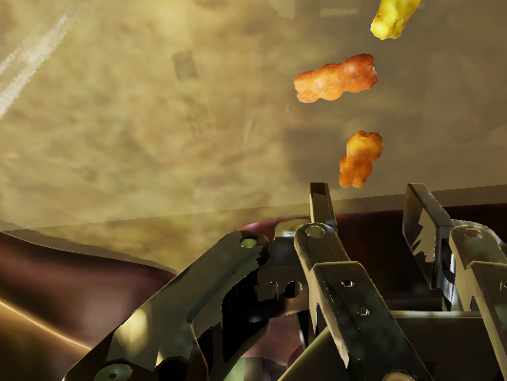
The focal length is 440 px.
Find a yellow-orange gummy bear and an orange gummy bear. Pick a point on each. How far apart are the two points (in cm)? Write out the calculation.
Yellow-orange gummy bear: pixel (362, 145), depth ≈ 17.1 cm
Orange gummy bear: pixel (320, 86), depth ≈ 15.2 cm
Gap across the image ≈ 2.8 cm
Depth gap = 17.1 − 15.2 = 1.9 cm
Total distance = √(gap across the image² + depth gap²) = √(2.8² + 1.9²) = 3.4 cm
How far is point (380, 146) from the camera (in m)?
0.173
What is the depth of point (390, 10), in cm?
13.1
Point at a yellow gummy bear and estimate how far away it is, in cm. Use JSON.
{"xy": [401, 7], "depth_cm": 13.0}
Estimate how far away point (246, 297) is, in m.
0.116
